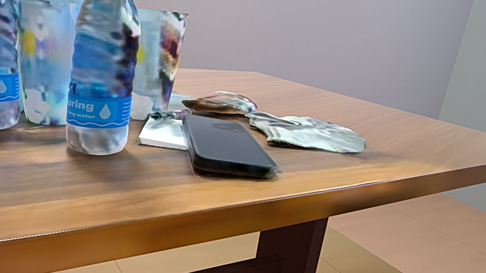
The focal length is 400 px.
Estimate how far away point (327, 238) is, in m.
1.814
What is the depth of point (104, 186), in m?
0.314
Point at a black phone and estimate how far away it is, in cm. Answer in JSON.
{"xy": [226, 139], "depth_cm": 42.7}
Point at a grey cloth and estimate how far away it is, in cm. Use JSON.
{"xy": [276, 133], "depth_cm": 51.0}
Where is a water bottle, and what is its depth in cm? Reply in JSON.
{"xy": [100, 96], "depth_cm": 35.9}
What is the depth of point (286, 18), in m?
1.753
